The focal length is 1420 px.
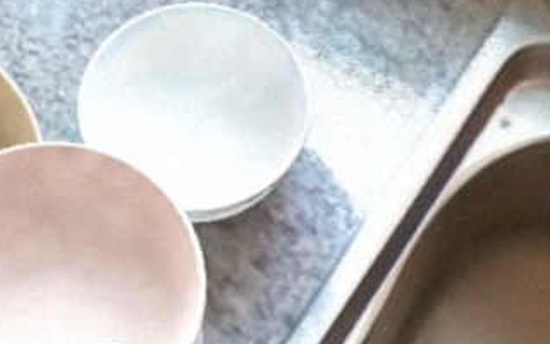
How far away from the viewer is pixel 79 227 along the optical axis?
0.567 metres

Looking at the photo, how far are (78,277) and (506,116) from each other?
0.339m

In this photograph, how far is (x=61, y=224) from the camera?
0.567 metres

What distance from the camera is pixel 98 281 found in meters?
0.567

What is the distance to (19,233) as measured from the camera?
1.852 feet

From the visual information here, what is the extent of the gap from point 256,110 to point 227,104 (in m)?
0.018

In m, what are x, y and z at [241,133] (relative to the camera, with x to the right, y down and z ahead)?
(-0.018, -0.021, 0.773)

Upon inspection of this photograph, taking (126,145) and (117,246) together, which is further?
(126,145)

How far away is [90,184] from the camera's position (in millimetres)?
554

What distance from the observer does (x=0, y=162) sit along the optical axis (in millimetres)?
538

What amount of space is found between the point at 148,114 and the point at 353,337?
0.164m

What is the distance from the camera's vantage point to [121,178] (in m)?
0.543

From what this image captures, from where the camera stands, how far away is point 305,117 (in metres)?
0.720

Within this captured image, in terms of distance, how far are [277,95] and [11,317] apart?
9.62 inches

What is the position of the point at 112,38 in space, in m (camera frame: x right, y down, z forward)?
(-0.084, -0.069, 0.732)
